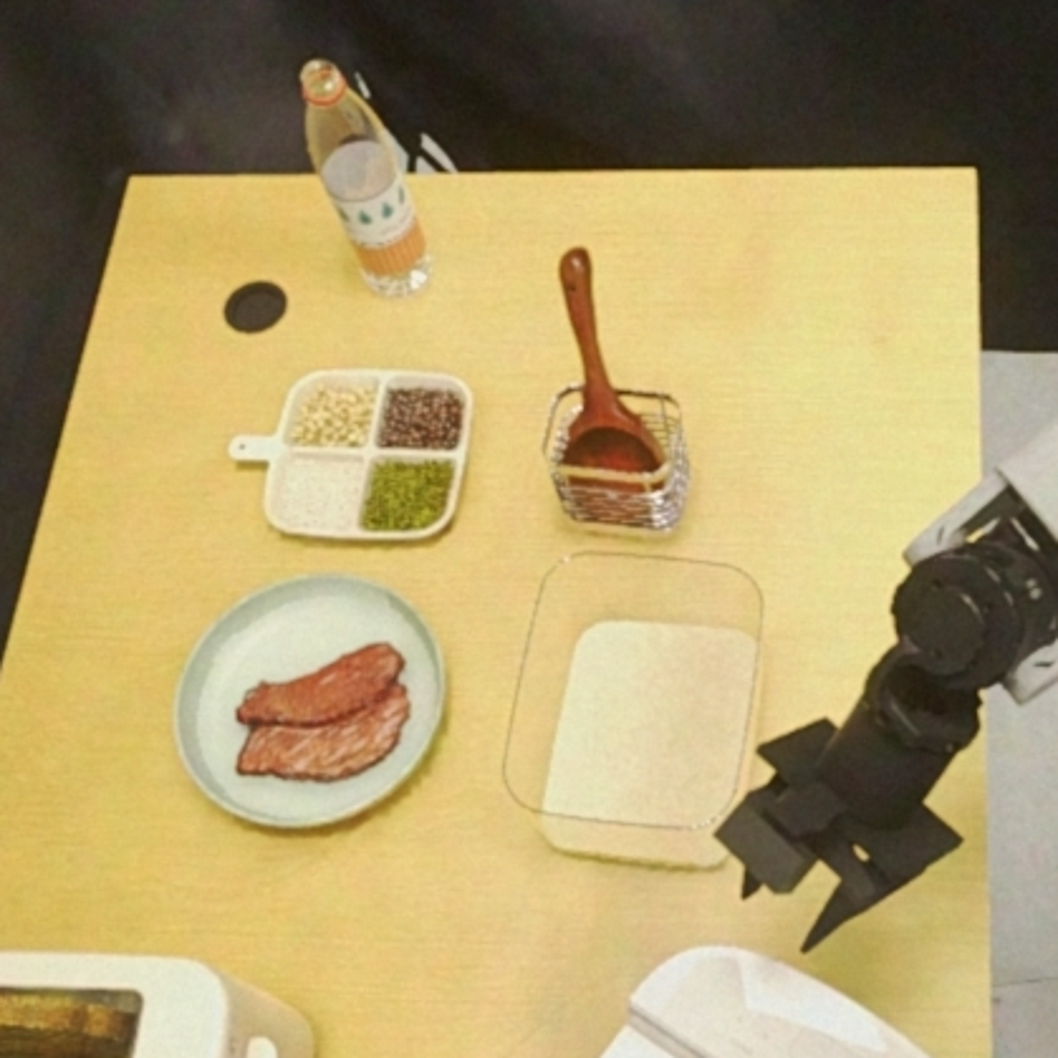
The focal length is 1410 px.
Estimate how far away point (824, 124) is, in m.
1.687
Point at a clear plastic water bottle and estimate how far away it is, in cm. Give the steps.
Location: (377, 205)
Opposite edges: (317, 61), (405, 297)
Size in the image = sqrt((405 - 317)^2 + (297 - 61)^2) = 252 px
Physical size ≈ 21.3 cm
Depth = focal length * physical size / size in the image = 1410 * 21.3 / 252 = 119.2 cm
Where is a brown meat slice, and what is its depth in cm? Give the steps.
Location: (357, 688)
Opposite edges: (237, 723), (406, 665)
Size in the image = sqrt((406 - 237)^2 + (723 - 665)^2) = 179 px
Physical size ≈ 13.4 cm
Depth = focal length * physical size / size in the image = 1410 * 13.4 / 179 = 105.6 cm
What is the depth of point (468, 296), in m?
1.242
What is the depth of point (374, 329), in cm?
123.5
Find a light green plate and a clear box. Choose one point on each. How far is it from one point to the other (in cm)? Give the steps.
Light green plate: pixel (266, 637), depth ≈ 112.1 cm
Clear box: pixel (688, 594), depth ≈ 103.9 cm
Offset across the image ≈ 34.0 cm
Depth offset = 112.1 - 103.9 = 8.2 cm
Straight-line distance = sqrt(offset across the image^2 + depth offset^2) = sqrt(34.0^2 + 8.2^2) = 35.0 cm
